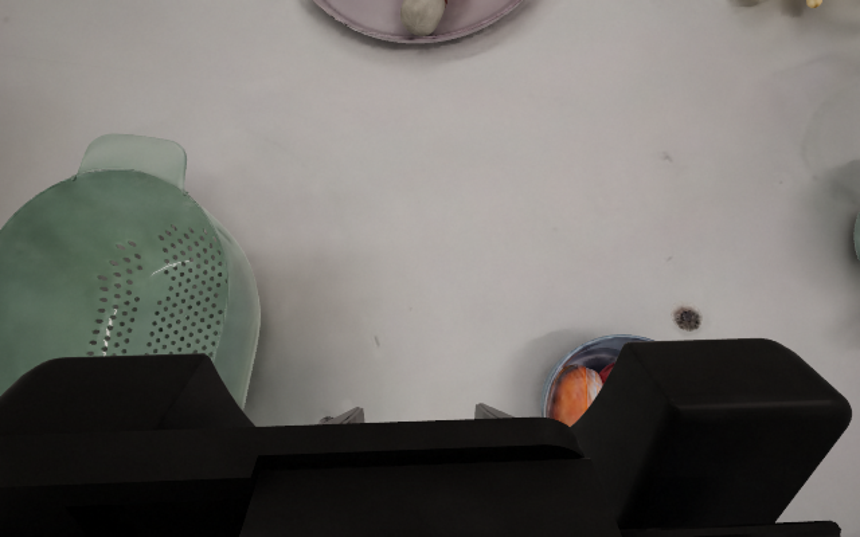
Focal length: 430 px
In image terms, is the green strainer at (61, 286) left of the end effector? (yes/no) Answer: yes
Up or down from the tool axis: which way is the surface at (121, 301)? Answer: down
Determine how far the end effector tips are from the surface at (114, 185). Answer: 0.292 metres
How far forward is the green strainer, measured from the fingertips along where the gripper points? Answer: 0.187 metres
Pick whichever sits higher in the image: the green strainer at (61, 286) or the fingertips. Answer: the green strainer at (61, 286)
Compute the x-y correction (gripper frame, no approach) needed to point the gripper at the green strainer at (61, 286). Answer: left: 0.278 metres; down: 0.062 metres
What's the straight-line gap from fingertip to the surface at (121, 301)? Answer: 0.341 metres
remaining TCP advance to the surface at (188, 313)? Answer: 0.199 metres
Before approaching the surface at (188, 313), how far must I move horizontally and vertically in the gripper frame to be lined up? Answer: left: 0.196 metres; down: 0.100 metres
